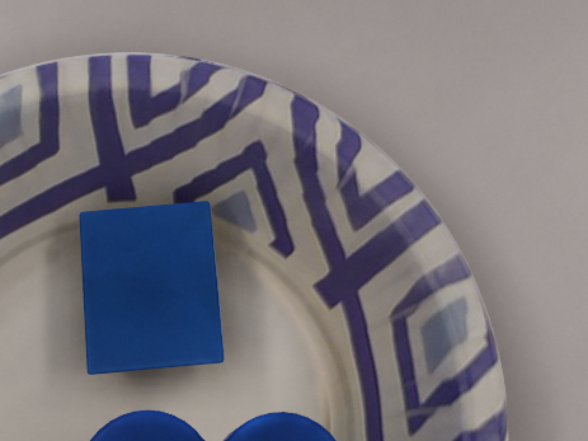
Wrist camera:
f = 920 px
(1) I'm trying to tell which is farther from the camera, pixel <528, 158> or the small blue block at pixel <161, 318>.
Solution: Pixel <528, 158>.
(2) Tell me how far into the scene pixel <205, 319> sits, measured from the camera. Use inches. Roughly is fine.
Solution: Approx. 8 in.
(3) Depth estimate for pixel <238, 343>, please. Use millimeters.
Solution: Approx. 215 mm.
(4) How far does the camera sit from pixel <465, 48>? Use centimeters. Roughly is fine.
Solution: Approx. 24 cm.
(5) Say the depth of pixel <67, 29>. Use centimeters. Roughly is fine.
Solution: Approx. 23 cm.
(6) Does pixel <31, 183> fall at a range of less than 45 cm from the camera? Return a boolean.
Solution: True
